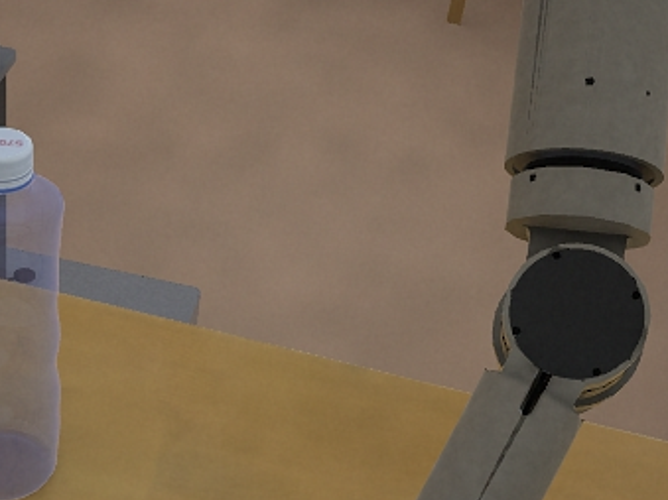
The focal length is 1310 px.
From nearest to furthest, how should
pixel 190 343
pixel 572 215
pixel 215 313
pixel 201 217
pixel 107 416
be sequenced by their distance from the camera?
pixel 572 215 < pixel 107 416 < pixel 190 343 < pixel 215 313 < pixel 201 217

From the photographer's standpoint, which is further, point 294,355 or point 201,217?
point 201,217

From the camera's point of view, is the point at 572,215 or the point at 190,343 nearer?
the point at 572,215

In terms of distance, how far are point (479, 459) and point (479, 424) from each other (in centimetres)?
1.4

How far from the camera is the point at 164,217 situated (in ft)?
7.659

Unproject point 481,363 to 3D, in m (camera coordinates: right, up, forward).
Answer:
(0.240, -0.185, 2.135)

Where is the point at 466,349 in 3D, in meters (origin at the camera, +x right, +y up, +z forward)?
(0.217, -0.164, 2.158)

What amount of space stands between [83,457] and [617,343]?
418 millimetres

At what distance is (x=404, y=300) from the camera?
2.242m

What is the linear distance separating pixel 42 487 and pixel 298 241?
1557 mm

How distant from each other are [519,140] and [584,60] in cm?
4.3

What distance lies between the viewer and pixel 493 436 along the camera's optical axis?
1.629 feet

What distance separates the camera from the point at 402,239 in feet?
7.844

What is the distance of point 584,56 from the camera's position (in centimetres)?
56.0

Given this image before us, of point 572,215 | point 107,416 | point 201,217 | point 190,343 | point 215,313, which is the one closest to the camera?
point 572,215

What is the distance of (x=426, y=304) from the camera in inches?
88.27

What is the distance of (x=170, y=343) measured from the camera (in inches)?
36.20

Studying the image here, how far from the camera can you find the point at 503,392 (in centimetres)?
50.2

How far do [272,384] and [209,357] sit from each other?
0.050 metres

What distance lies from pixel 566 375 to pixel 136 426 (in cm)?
40.7

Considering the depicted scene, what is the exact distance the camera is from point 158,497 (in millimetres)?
801

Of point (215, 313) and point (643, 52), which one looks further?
point (215, 313)

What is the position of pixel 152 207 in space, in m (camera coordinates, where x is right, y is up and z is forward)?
(-0.327, 0.076, 2.354)
